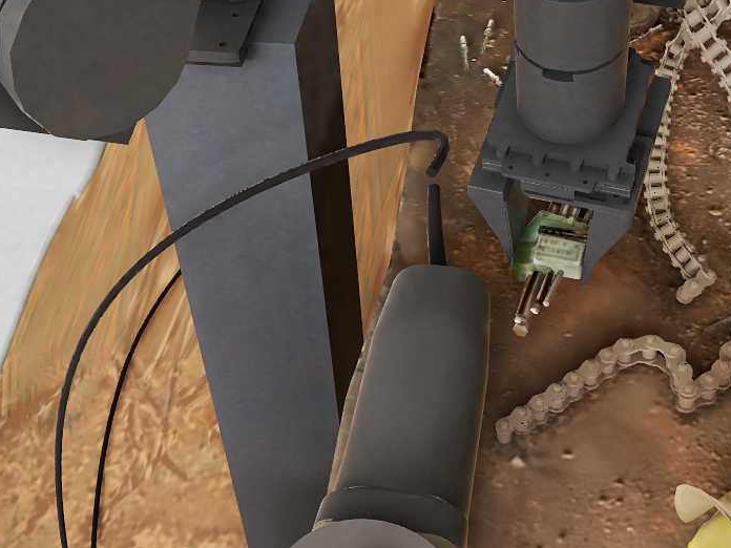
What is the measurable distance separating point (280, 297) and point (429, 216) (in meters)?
0.439

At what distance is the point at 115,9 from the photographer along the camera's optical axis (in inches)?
13.70

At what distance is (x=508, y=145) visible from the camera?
2.067ft

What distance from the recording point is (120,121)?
0.372 meters

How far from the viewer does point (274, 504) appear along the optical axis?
4.613 feet

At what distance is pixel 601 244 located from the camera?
2.138 ft

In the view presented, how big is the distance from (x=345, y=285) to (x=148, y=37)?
0.866m

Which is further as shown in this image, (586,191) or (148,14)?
(586,191)

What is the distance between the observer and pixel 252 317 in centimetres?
116.1

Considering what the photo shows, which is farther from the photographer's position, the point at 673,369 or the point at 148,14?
the point at 673,369

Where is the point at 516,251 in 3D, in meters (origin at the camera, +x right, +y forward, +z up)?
(0.088, 0.693, 0.013)

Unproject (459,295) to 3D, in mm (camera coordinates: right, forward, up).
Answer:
(51, 634, -12)

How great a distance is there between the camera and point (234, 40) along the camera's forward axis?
35.54 inches

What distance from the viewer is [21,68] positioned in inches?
13.30

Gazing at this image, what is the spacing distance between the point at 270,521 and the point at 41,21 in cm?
116.5

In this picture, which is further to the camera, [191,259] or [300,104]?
[191,259]

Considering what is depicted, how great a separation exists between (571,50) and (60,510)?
0.873 meters
